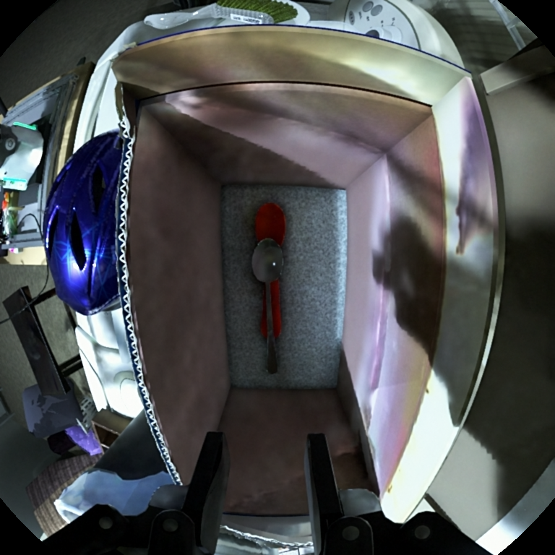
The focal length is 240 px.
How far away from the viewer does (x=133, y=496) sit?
128 millimetres

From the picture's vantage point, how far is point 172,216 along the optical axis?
144mm

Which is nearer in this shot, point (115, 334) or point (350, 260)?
point (350, 260)

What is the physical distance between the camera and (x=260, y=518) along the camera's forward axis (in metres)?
0.127

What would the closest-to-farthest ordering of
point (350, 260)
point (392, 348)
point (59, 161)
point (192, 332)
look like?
point (392, 348)
point (192, 332)
point (350, 260)
point (59, 161)

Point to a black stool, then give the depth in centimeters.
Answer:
[48, 385], 62.9 centimeters

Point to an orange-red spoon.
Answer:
(268, 213)

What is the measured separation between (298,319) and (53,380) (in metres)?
1.057

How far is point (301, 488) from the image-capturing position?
0.511ft

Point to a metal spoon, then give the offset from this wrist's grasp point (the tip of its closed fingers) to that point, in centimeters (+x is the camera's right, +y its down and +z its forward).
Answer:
(268, 261), offset (-0.6, -8.6, 19.5)

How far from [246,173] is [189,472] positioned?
0.896 feet

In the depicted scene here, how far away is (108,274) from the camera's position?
8.35 inches

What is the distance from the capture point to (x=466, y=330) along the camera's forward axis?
78 millimetres

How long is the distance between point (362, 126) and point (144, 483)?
0.338m

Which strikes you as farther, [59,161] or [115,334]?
[59,161]

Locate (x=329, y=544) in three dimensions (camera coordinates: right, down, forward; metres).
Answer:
(0.012, 0.064, 0.032)

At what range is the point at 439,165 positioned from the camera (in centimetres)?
9.4

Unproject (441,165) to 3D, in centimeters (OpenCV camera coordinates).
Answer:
(8.0, -5.5, 9.2)

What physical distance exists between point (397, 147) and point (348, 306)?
7.54 inches

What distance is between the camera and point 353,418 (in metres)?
0.233
